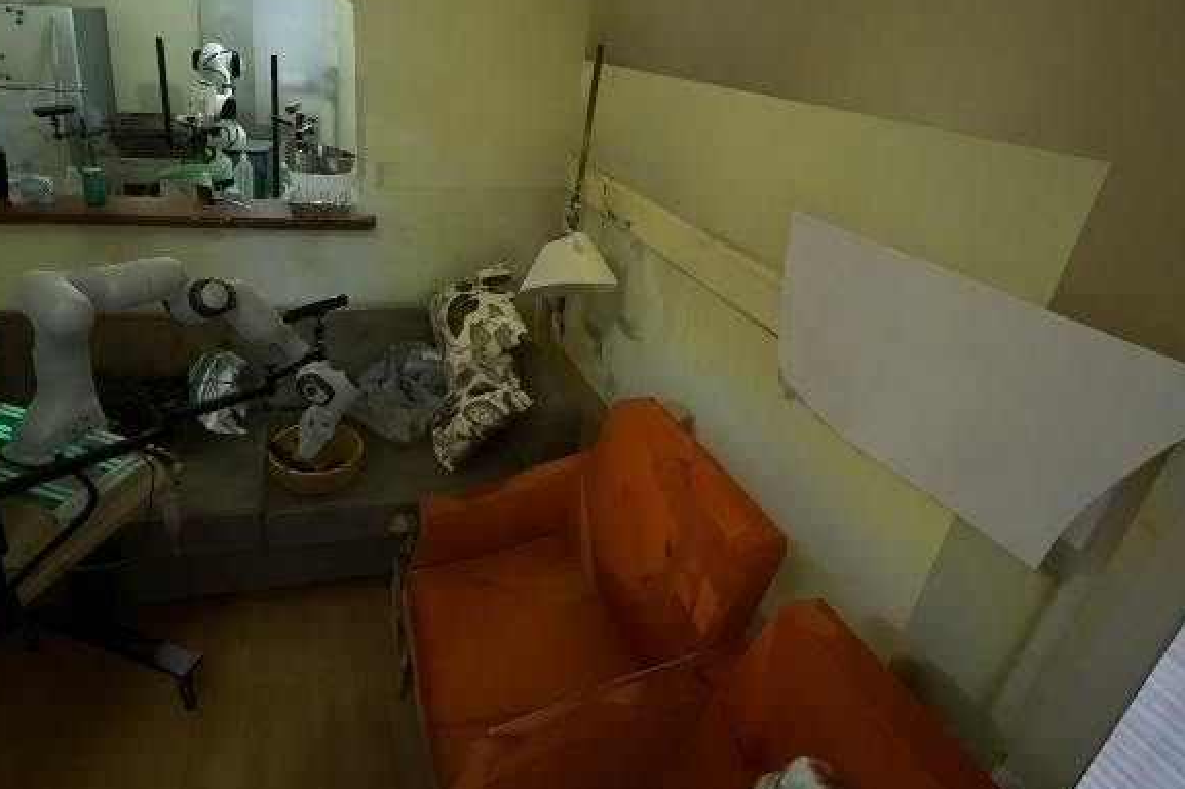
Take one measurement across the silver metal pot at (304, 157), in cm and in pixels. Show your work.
Actual span ~ 23.3 cm
Edges: (285, 153), (353, 164)
Apparent span = sqrt((353 - 285)**2 + (164 - 153)**2) = 69 px
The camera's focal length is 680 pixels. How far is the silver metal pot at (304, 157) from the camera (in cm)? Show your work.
Depth = focal length * actual span / apparent span = 680 * 23.3 / 69 = 229.6 cm
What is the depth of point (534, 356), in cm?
236.1
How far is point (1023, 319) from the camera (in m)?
0.932
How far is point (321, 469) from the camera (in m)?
2.137
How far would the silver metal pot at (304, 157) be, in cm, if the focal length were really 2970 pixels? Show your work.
Depth = focal length * actual span / apparent span = 2970 * 23.3 / 69 = 1002.9 cm
